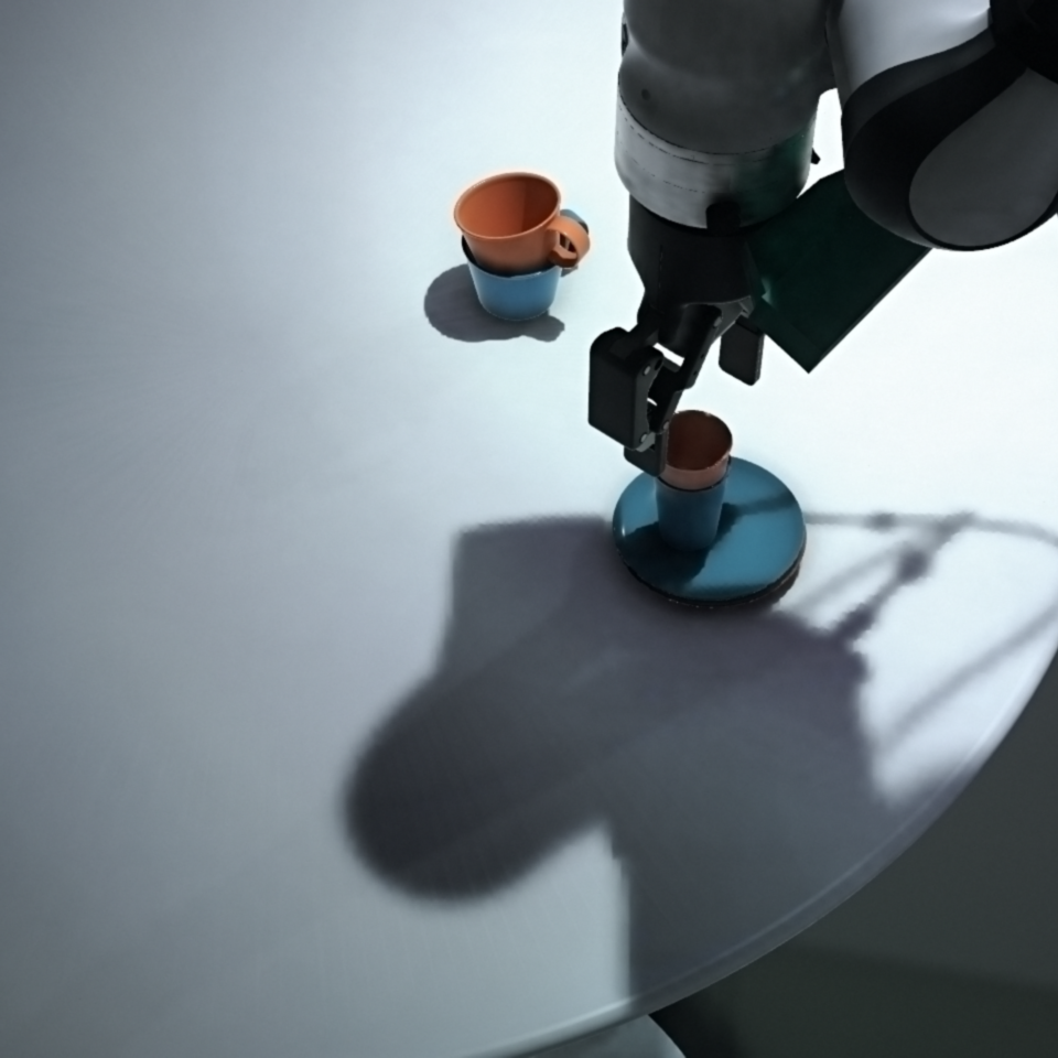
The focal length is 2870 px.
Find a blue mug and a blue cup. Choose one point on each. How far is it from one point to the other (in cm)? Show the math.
Blue mug: pixel (528, 300), depth ≈ 157.0 cm
Blue cup: pixel (687, 515), depth ≈ 144.7 cm
Gap in the image plane ≈ 14.7 cm
Depth gap = 157.0 − 144.7 = 12.3 cm
Straight-line distance = √(gap in the image plane² + depth gap²) = √(14.7² + 12.3²) = 19.2 cm
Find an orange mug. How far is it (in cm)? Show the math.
Pixel: (519, 205)
Edges: (471, 253), (559, 206)
Size in pixels = √((559 − 471)² + (253 − 206)²) = 100 px
True size ≈ 5.5 cm
Depth = focal length × true size / size in pixels = 2870 × 5.5 / 100 = 157.8 cm
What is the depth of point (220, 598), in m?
1.453
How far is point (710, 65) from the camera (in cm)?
118.4
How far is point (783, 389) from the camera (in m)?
1.559
